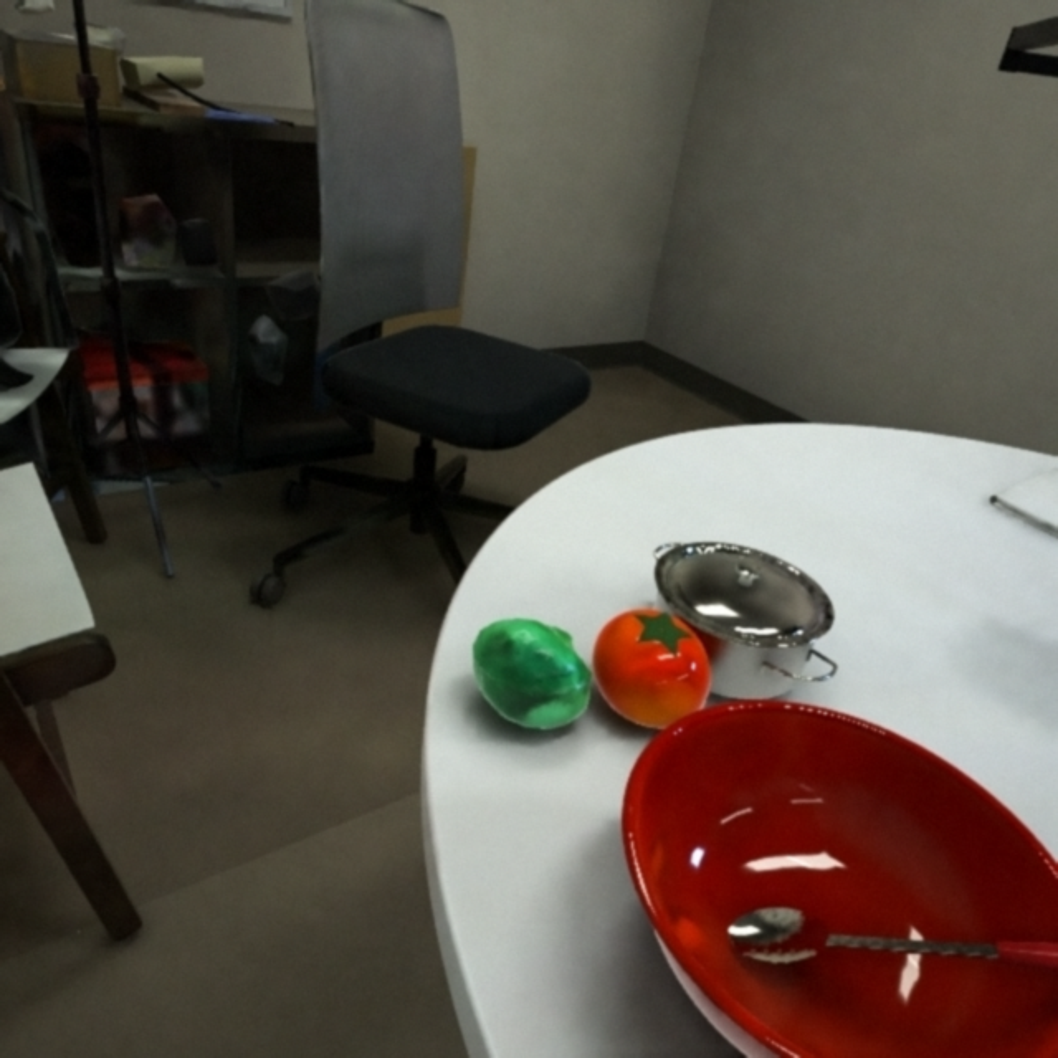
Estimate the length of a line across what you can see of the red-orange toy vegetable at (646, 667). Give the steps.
Actual size ≈ 5.5 cm
Endpoints: (601, 692), (698, 641)
Size in pixels = sqrt((698 - 601)^2 + (692 - 641)^2) = 110 px
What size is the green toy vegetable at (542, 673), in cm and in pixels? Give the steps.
Actual size ≈ 5.7 cm
Endpoints: (474, 673), (591, 673)
Size in pixels = 591 - 474 = 117 px
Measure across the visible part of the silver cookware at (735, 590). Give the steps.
Actual size ≈ 9.9 cm
Endpoints: (656, 564), (832, 623)
Size in pixels = sqrt((832 - 656)^2 + (623 - 564)^2) = 186 px
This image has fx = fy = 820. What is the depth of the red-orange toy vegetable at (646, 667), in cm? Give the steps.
Depth = focal length * actual size / size in pixels = 820 * 5.5 / 110 = 41.0 cm
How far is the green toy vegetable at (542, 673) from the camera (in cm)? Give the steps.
Depth = focal length * actual size / size in pixels = 820 * 5.7 / 117 = 39.9 cm
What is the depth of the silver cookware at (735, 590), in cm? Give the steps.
Depth = focal length * actual size / size in pixels = 820 * 9.9 / 186 = 43.6 cm
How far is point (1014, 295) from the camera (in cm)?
213.2
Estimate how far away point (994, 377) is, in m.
2.211
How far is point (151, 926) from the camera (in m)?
1.048
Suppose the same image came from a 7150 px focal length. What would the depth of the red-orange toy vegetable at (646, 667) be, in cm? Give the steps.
Depth = focal length * actual size / size in pixels = 7150 * 5.5 / 110 = 357.5 cm
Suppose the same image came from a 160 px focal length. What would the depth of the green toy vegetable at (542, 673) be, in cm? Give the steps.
Depth = focal length * actual size / size in pixels = 160 * 5.7 / 117 = 7.8 cm
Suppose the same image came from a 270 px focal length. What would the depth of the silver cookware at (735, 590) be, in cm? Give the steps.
Depth = focal length * actual size / size in pixels = 270 * 9.9 / 186 = 14.4 cm
